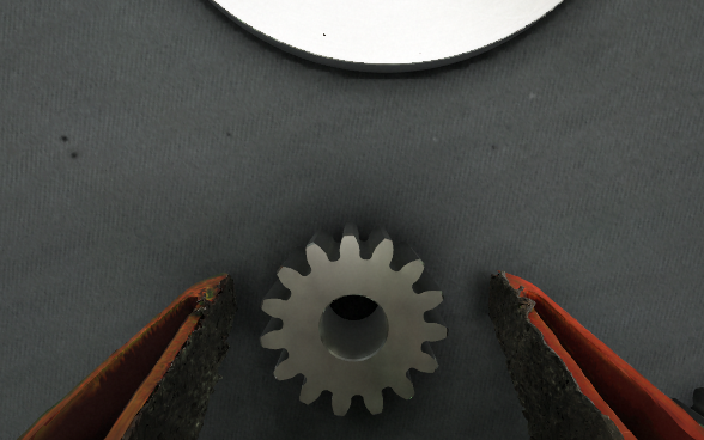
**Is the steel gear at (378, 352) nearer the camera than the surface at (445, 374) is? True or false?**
true

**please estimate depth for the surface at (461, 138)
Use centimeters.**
Around 11.0 centimeters.

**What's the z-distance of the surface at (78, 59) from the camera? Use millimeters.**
Close to 108 millimeters.

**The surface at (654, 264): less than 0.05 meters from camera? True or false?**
false

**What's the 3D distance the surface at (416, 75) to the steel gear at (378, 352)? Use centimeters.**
Close to 7.2 centimeters.

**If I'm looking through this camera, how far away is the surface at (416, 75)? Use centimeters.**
Roughly 10.8 centimeters.

